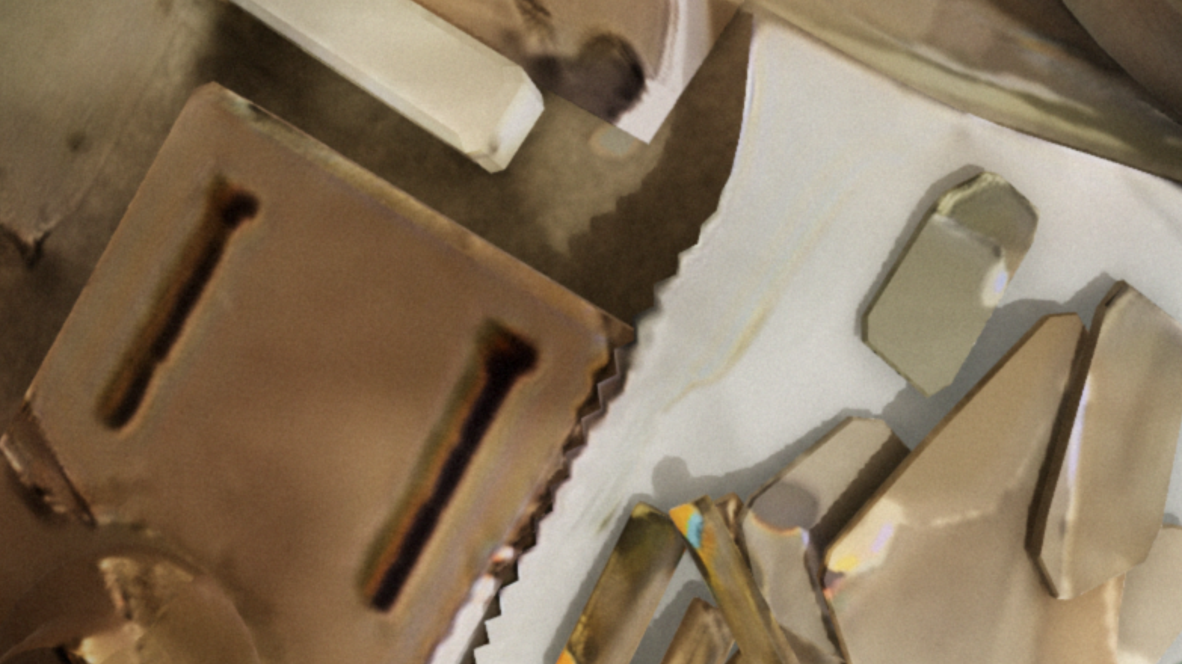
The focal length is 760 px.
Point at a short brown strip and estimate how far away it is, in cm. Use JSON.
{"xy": [613, 649], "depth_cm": 24.5}
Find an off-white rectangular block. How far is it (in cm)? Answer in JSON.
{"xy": [485, 95], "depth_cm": 25.7}
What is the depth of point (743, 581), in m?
0.227
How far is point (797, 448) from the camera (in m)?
0.244
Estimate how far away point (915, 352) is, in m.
0.229
